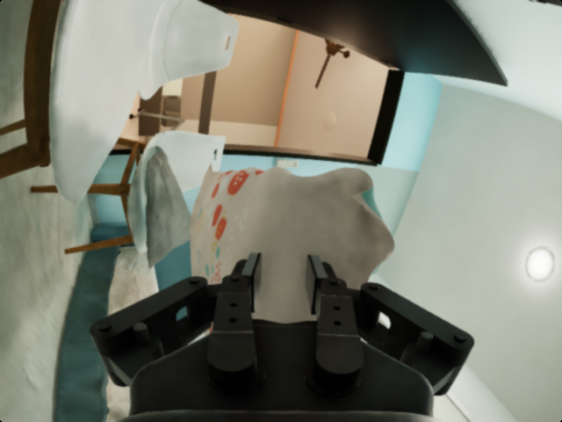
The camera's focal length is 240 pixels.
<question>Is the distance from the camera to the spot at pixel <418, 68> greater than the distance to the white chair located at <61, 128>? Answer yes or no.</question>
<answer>yes</answer>
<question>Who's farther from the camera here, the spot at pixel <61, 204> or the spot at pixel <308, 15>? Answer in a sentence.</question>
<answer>Of the two, the spot at pixel <61, 204> and the spot at pixel <308, 15>, the farther is the spot at pixel <308, 15>.</answer>
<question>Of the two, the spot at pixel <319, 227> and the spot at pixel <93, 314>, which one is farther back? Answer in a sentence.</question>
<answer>Depth comparison of the spot at pixel <319, 227> and the spot at pixel <93, 314>: the farther is the spot at pixel <93, 314>.</answer>
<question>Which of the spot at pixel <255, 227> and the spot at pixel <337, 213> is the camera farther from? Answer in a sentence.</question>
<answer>Between the spot at pixel <255, 227> and the spot at pixel <337, 213>, the one lying at greater depth is the spot at pixel <255, 227>.</answer>
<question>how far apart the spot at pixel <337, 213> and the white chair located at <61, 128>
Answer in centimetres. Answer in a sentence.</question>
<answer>Going straight from the spot at pixel <337, 213> to the white chair located at <61, 128> covers 22.5 cm.</answer>
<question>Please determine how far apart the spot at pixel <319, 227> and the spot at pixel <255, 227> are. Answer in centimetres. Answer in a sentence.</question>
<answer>In the real scene, the spot at pixel <319, 227> and the spot at pixel <255, 227> are separated by 6.2 cm, point to point.</answer>
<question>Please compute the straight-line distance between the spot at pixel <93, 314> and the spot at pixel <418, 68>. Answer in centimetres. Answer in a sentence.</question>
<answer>The estimated distance from the spot at pixel <418, 68> to the spot at pixel <93, 314> is 227.3 cm.</answer>
